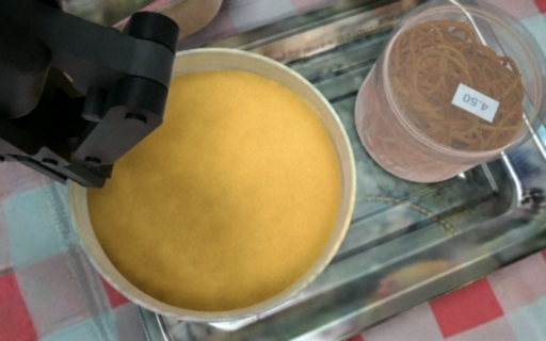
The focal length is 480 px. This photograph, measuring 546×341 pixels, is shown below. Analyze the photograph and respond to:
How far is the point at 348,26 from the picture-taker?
29.8 centimetres

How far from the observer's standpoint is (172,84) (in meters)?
0.218

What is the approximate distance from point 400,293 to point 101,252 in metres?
0.155

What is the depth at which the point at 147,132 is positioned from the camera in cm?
12.0

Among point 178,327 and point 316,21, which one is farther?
point 316,21

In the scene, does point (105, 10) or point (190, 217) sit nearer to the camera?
point (190, 217)

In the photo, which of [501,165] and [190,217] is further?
[501,165]

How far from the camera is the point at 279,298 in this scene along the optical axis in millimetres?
183

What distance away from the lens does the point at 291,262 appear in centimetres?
19.9

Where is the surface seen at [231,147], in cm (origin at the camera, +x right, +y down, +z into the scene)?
(-1.8, -1.0, 21.0)

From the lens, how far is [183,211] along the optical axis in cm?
20.1

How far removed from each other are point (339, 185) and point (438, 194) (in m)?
0.103

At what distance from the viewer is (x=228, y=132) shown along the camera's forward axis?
0.694ft

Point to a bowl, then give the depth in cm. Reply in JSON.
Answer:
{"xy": [348, 191], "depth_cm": 20.0}

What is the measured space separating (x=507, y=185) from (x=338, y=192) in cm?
14.0

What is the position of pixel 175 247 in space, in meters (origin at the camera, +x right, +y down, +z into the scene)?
(-0.040, 0.032, 0.197)

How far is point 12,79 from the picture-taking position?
100mm

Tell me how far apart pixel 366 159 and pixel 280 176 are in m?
0.097
